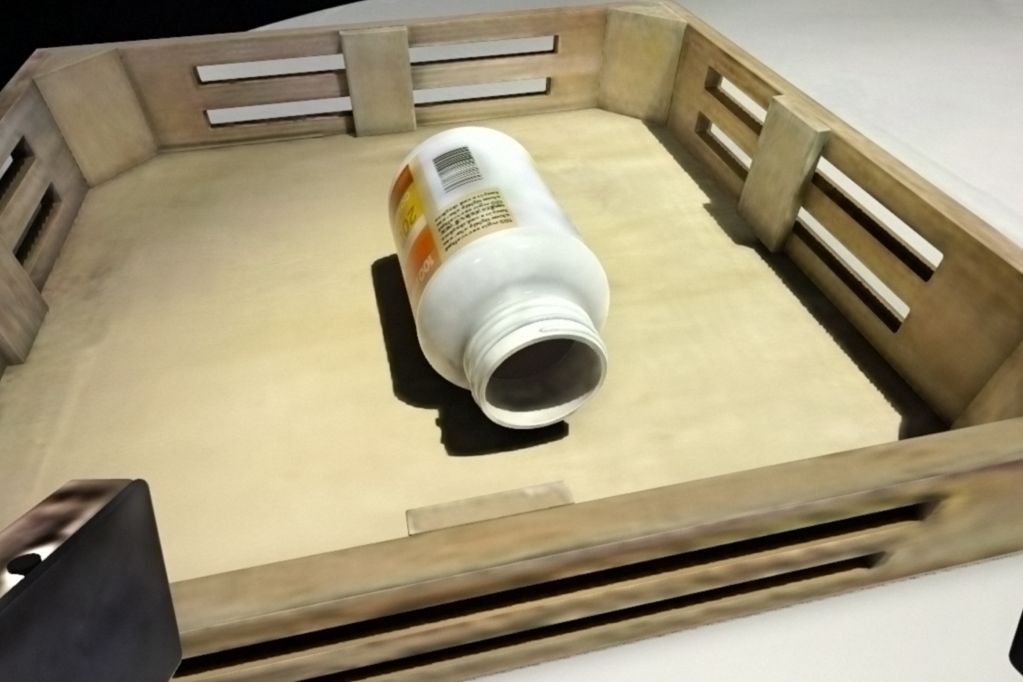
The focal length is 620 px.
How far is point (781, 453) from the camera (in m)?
0.177
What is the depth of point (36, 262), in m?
0.232
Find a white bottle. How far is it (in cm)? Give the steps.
Pixel: (501, 258)
Opposite edges: (417, 330), (576, 227)
Span in pixels = √((576 − 417)² + (330 − 227)²) = 189 px
Real span ≈ 5.2 cm
Distance from the camera = focal length × real span / span in pixels = 620 × 5.2 / 189 = 17.1 cm
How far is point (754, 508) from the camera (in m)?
0.109
